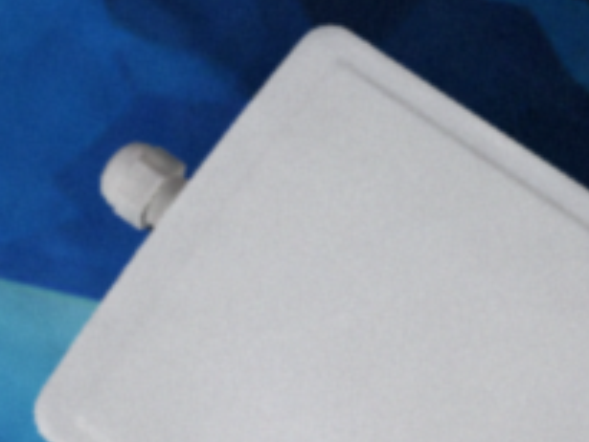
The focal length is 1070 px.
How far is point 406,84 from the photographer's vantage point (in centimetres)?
36.3

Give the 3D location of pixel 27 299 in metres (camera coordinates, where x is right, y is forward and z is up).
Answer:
(-0.138, 0.558, -0.041)

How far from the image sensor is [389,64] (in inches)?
14.36

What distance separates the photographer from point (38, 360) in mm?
553

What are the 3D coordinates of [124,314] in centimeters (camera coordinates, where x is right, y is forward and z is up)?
(-5.6, 35.5, -3.1)

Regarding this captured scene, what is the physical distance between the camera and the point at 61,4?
583mm

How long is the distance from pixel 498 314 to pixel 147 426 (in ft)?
0.390

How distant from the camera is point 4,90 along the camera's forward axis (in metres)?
0.581

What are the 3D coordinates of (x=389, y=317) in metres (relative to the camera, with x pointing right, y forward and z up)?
(0.031, 0.348, -0.031)

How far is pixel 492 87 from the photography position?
1.856 feet

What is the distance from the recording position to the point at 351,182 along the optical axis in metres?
0.357

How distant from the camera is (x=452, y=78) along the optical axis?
1.858 ft

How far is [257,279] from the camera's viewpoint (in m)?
0.353
